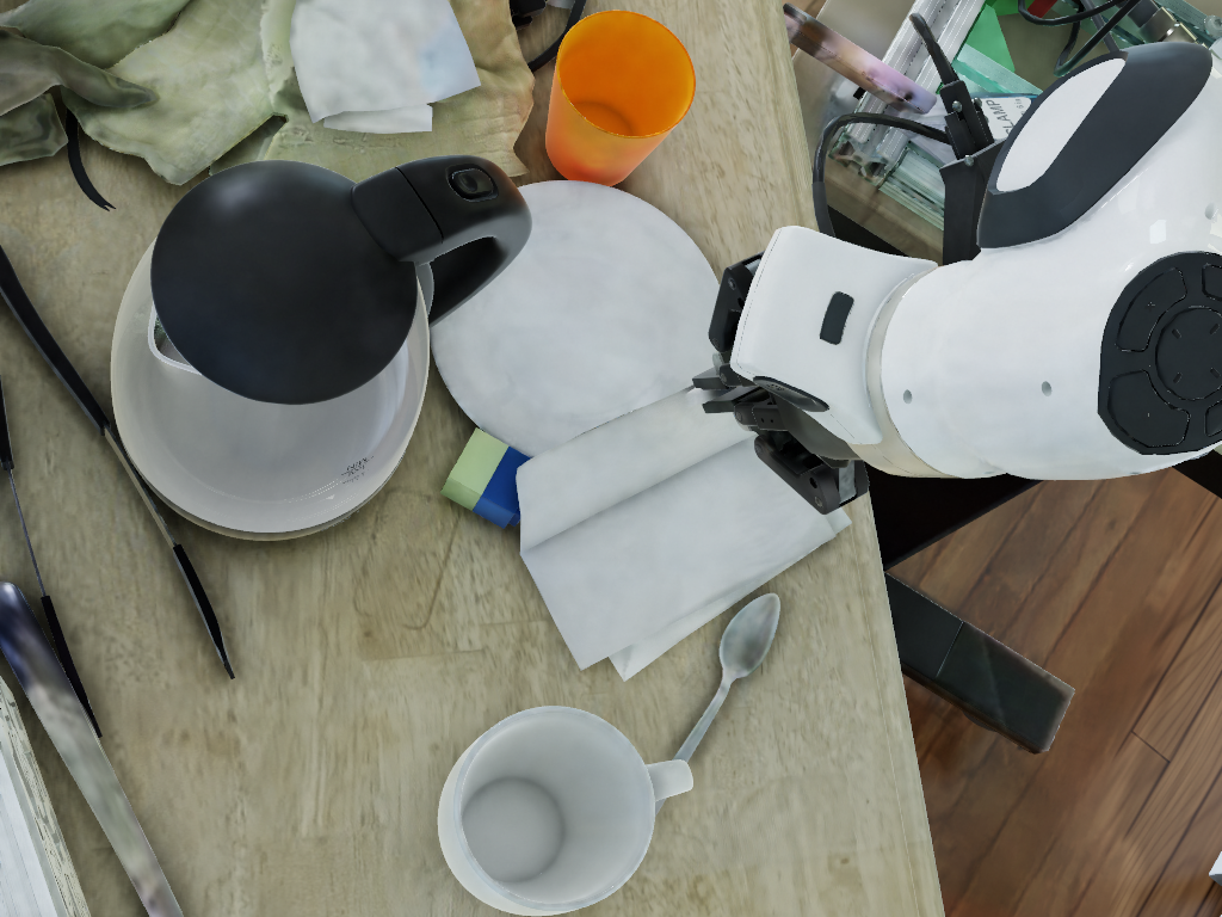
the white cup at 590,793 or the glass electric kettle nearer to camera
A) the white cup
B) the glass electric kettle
B) the glass electric kettle
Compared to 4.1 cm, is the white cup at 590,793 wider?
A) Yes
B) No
A) Yes
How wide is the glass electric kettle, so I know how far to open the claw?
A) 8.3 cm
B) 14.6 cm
B) 14.6 cm
